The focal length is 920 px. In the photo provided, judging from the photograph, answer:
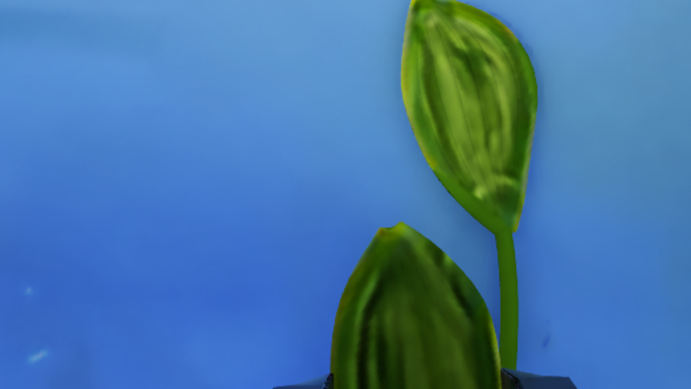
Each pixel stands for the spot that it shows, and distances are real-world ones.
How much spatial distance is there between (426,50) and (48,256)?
0.136m

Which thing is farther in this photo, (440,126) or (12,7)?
(12,7)

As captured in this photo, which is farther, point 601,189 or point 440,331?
point 601,189

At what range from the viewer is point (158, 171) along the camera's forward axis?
0.294 meters

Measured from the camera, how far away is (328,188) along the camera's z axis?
0.291m

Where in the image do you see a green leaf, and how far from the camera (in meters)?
(395, 352), 0.225 meters

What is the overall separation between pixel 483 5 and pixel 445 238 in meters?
0.079

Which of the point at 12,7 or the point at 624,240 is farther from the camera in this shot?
the point at 12,7

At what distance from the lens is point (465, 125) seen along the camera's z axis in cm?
28.9

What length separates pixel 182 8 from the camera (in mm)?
307

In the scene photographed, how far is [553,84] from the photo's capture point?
29.5 cm

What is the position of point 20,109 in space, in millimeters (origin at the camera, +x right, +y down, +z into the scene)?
(-106, -28, 301)

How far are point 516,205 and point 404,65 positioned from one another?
0.188 ft

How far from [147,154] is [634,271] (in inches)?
6.16

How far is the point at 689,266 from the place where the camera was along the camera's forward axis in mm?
280

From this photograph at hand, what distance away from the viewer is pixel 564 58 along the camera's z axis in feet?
0.973

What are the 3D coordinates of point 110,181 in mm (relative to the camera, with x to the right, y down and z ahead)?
(-75, -4, 294)

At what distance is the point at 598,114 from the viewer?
0.292 meters
